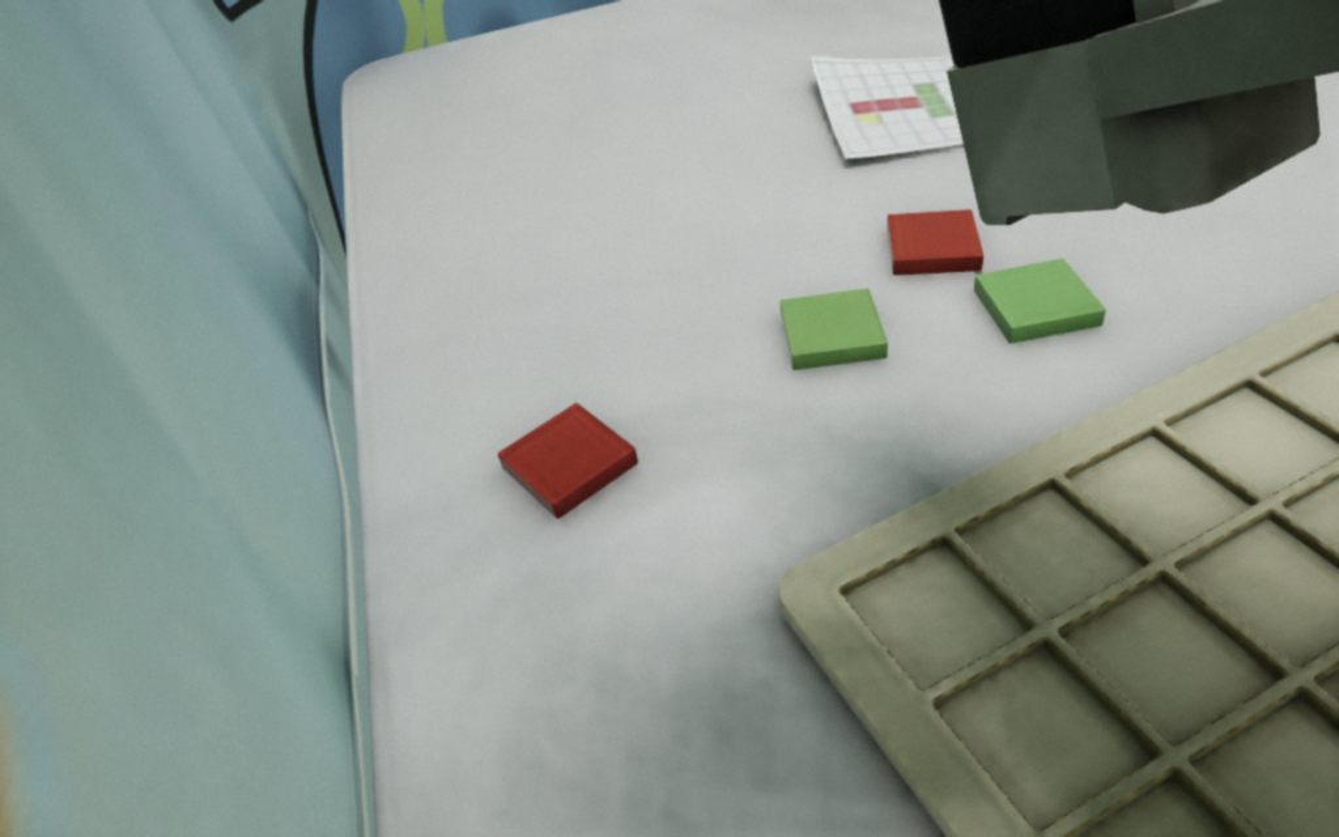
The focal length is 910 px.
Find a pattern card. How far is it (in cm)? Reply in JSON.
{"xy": [863, 103], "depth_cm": 33.4}
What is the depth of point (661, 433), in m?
0.231
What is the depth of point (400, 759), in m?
0.175
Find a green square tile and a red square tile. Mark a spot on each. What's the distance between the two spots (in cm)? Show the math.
Green square tile: pixel (1038, 293), depth ≈ 24.1 cm
Red square tile: pixel (914, 242), depth ≈ 26.6 cm
Gap across the image ≈ 3.2 cm
Depth gap = 26.6 - 24.1 = 2.5 cm
Straight-line distance = sqrt(gap across the image^2 + depth gap^2) = sqrt(3.2^2 + 2.5^2) = 4.1 cm
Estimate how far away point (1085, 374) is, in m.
0.225
